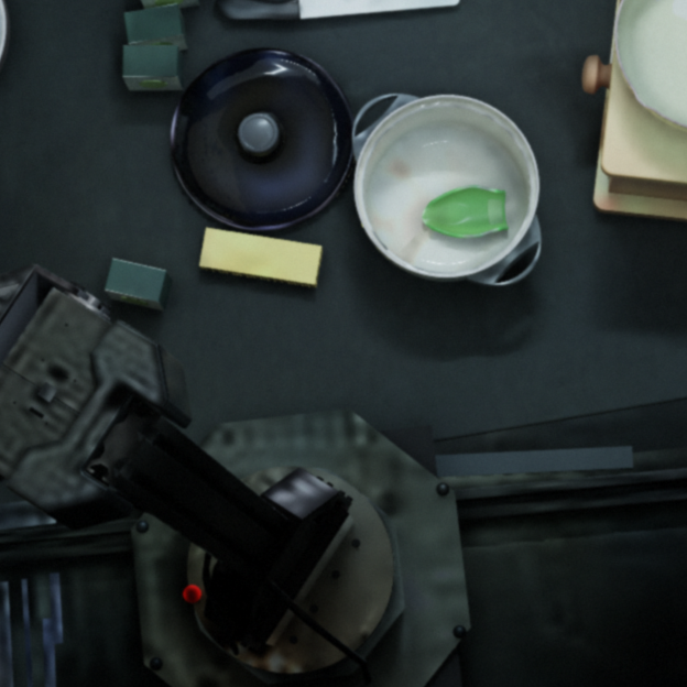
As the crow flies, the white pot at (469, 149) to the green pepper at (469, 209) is 0.04 m.
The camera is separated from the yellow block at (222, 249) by 1.69 m.
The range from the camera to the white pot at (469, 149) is 1.70 m.
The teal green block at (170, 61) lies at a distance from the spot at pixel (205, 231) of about 0.11 m.
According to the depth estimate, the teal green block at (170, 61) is 1.68 m from the camera.
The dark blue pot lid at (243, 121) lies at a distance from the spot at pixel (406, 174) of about 0.11 m.
